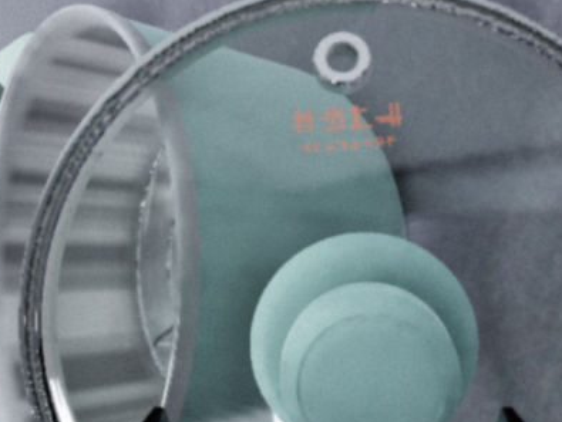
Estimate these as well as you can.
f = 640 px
distance from camera to the spot at pixel <400, 414>	10.6 centimetres
distance from camera to the spot at pixel <310, 337>	10.8 centimetres
distance from camera to the spot at pixel <2, 191>	27.0 centimetres
distance from camera to the spot at pixel <185, 53>	14.7 centimetres
distance from camera to the spot at pixel <342, 394>	10.6 centimetres
distance from camera to the spot at pixel <413, 321>	10.6 centimetres
depth to the spot at pixel <278, 380>	13.3 centimetres
